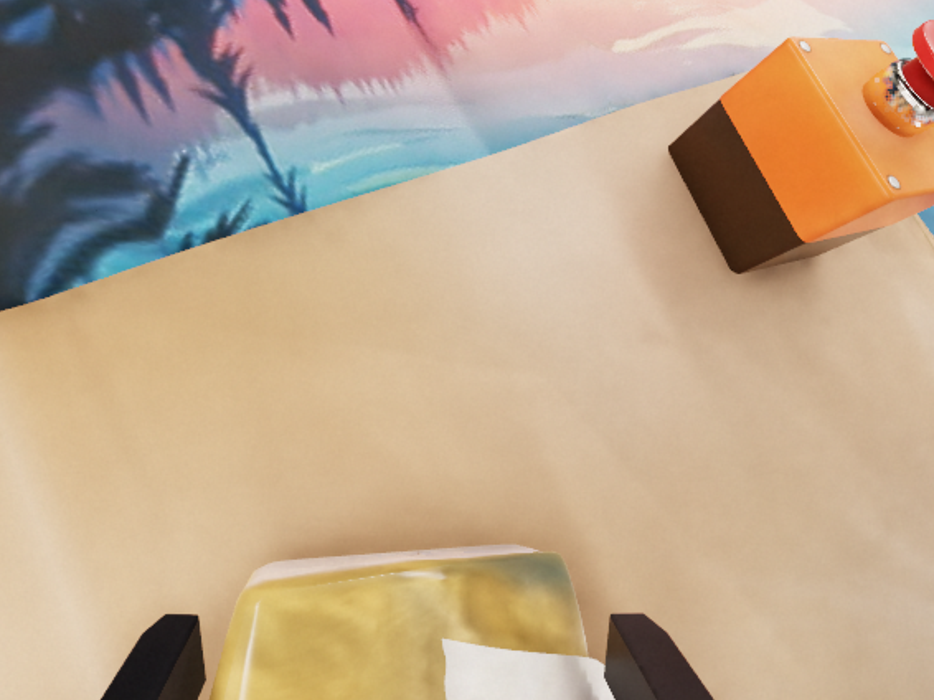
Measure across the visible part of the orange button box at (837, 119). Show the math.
Actual size: about 8.9 cm
Edges: (799, 36), (886, 226)
Apparent size = sqrt((886 - 799)^2 + (226 - 36)^2) = 209 px
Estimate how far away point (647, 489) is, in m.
0.167
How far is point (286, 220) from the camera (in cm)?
16.3
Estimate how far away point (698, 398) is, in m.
0.188
